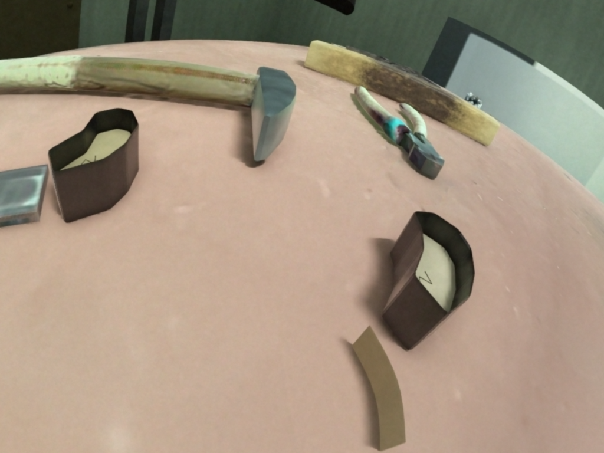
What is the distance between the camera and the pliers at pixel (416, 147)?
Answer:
8.7 inches
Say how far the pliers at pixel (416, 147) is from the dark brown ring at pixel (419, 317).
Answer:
6.4 inches
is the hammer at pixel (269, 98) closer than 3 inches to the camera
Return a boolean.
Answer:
false
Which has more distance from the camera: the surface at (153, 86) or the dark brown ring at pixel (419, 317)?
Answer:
the surface at (153, 86)
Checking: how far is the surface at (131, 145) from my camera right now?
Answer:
4.5 inches
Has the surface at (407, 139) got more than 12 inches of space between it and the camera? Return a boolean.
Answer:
false
